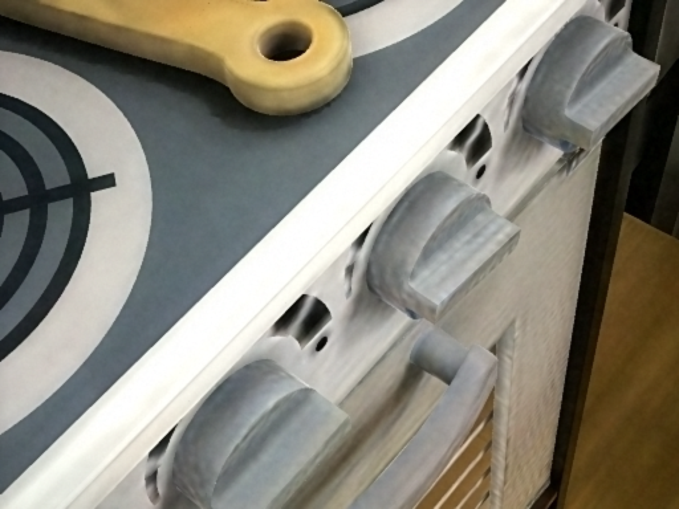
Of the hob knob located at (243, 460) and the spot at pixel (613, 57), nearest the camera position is the hob knob located at (243, 460).
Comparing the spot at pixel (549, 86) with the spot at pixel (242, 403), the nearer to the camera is the spot at pixel (242, 403).
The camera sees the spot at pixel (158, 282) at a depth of 214 mm.
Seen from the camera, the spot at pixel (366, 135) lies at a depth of 231 mm.
